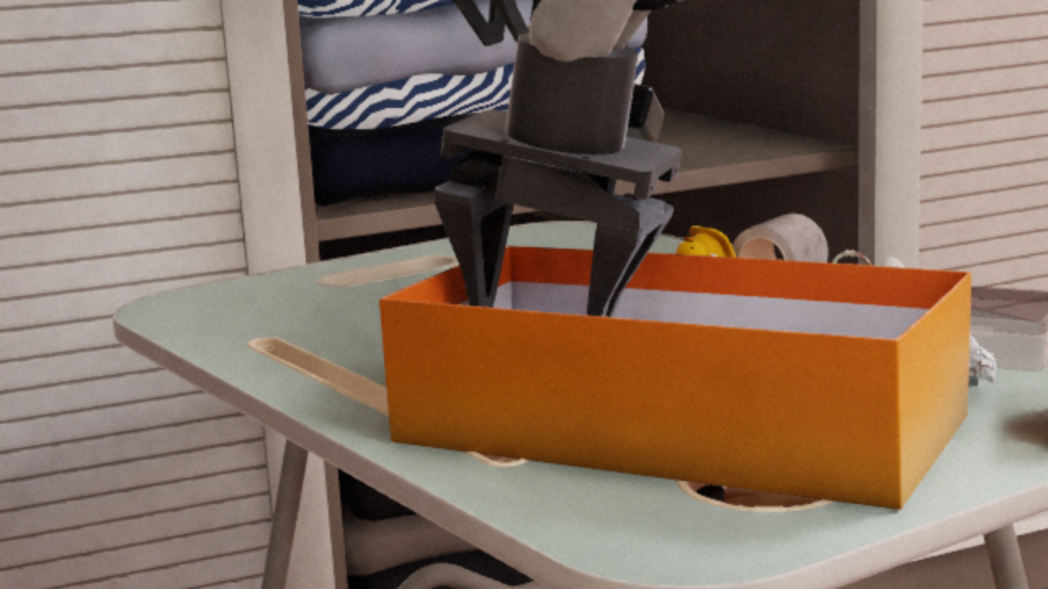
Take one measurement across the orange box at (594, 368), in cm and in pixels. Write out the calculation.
Actual size ≈ 26.6 cm
Endpoints: (384, 355), (967, 392)
Size in pixels = sqrt((967 - 384)^2 + (392 - 355)^2) = 584 px
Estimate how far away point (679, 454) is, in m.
0.70
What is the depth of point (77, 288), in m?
1.33
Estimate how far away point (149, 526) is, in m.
1.41
